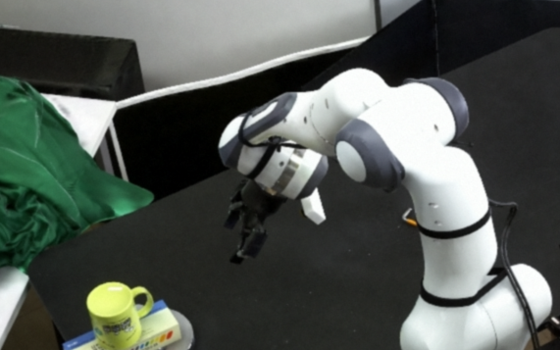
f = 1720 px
(1) What is the depth value of the yellow green mug at [113, 314] in cm?
Solution: 307 centimeters.
(2) How far away from the viewer does point [219, 231] sit in cm?
Solution: 341 centimeters, roughly.
(3) point [441, 279] further from lens than point [219, 6]
Solution: No.
(4) Which has the larger depth value, point [19, 168] or point [432, 322]?
Solution: Point [19, 168] is further.
(5) Tell me the distance from the viewpoint to point [493, 106]. (in cm)
Solution: Close to 359 centimeters.
(6) what is distance of point [0, 131] to the camera
(in cm)
Solution: It's about 344 centimeters away.
